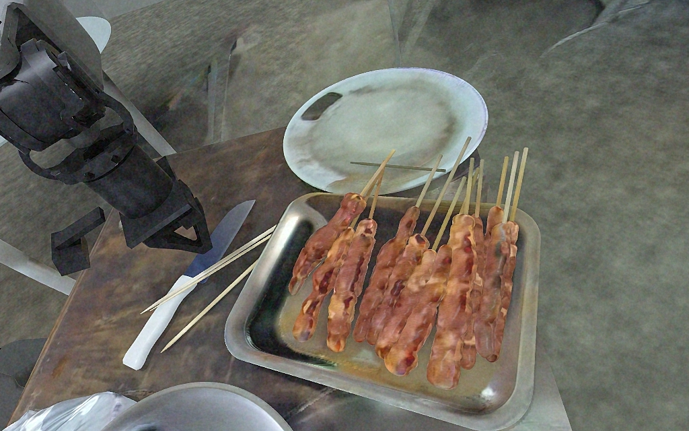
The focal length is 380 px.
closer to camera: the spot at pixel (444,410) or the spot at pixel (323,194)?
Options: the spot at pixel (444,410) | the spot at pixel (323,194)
the spot at pixel (444,410)
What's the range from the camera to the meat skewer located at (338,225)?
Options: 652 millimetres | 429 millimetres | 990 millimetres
429 millimetres
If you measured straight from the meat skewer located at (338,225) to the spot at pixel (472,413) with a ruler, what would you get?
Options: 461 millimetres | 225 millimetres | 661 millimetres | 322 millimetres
225 millimetres
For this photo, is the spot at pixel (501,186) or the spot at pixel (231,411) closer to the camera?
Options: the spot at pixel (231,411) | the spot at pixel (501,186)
the spot at pixel (231,411)
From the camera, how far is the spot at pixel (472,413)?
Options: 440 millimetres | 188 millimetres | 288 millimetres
288 millimetres
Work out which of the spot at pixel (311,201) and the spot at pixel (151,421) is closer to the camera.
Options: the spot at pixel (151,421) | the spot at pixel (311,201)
the spot at pixel (151,421)
